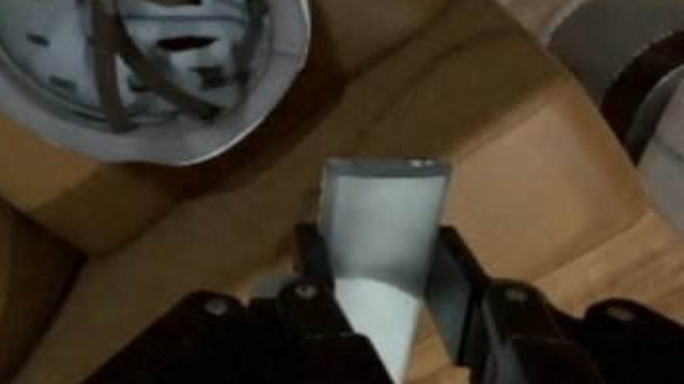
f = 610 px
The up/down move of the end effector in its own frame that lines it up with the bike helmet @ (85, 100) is 23 millimetres down.
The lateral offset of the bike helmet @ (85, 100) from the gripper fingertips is 168 millimetres to the left.
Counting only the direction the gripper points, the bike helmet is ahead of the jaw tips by 326 millimetres.
